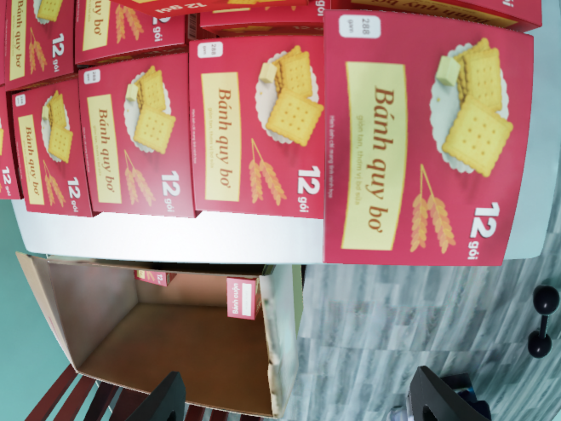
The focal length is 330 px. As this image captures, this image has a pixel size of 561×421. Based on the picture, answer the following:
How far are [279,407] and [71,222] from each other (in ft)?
1.37

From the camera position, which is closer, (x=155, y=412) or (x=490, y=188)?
(x=155, y=412)

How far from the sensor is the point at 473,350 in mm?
1307

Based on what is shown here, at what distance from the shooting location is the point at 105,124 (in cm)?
20.3

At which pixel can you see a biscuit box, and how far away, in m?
[455,193], 0.126 m

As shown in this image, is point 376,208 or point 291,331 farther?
point 291,331

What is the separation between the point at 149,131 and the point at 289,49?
0.340ft

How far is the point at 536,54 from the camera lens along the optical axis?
234mm

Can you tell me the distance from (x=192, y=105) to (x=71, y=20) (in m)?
0.13

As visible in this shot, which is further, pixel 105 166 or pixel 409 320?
pixel 409 320

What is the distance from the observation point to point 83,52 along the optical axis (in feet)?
0.61

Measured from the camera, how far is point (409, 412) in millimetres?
1319

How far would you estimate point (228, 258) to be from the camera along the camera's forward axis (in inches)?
14.29

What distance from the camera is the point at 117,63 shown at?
188 mm

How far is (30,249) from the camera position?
16.60 inches

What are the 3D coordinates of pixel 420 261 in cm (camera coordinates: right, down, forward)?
(6.5, 2.3, 14.1)

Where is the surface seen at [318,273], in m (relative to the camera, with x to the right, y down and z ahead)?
(0.152, 0.248, 1.283)

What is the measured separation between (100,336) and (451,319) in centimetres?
134.5
